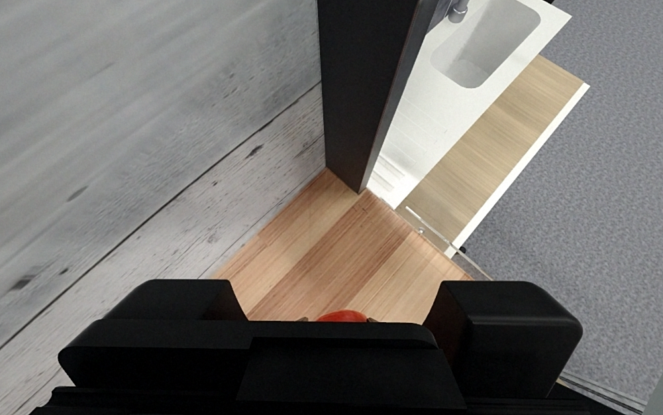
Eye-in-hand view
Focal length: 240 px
(1) I wonder if pixel (x=510, y=290) is further away from the camera than pixel (x=644, y=337).
a) Yes
b) No
Solution: b
(2) Is pixel (x=516, y=24) farther from the camera than pixel (x=662, y=228)?
a) Yes
b) No
Solution: b
(3) Along the viewing direction, how far away is pixel (x=362, y=265)?
a) 0.39 m
b) 1.17 m
c) 0.23 m
d) 0.68 m
Solution: c
(4) What's the camera depth reading for pixel (x=356, y=221)?
a) 0.17 m
b) 0.12 m
c) 0.09 m
d) 0.24 m
Solution: d
